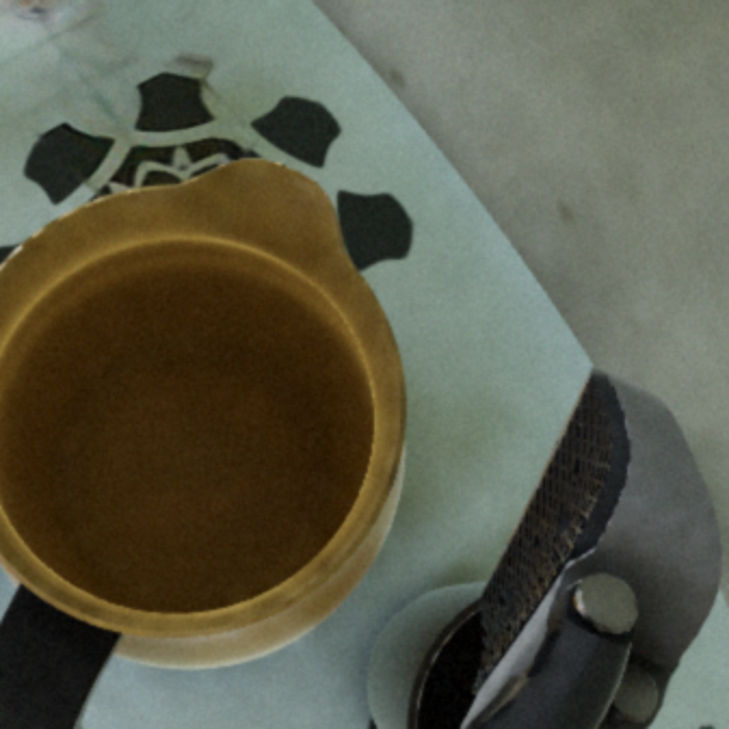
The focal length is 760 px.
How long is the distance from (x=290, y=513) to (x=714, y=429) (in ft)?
0.52

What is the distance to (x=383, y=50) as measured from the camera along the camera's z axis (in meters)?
0.31

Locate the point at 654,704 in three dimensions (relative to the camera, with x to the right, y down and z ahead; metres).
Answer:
(0.038, 0.041, 0.084)

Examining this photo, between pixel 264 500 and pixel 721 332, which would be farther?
pixel 264 500

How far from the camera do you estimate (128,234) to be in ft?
0.56

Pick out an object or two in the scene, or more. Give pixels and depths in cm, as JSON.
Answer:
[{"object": "mustard-orange jug", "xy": [161, 483], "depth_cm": 25.8}]

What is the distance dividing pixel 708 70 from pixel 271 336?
17.0 cm

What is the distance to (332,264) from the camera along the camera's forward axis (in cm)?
16.3

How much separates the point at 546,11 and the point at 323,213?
0.12 metres

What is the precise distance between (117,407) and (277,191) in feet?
0.43

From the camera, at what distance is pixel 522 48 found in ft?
0.79

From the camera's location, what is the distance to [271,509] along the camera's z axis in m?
0.26

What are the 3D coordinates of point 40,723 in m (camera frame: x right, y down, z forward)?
(-0.063, 0.073, 0.131)

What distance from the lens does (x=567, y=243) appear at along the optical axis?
0.920 feet

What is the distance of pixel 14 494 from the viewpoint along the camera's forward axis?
0.23m

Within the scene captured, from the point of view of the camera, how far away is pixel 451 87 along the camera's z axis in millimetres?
287
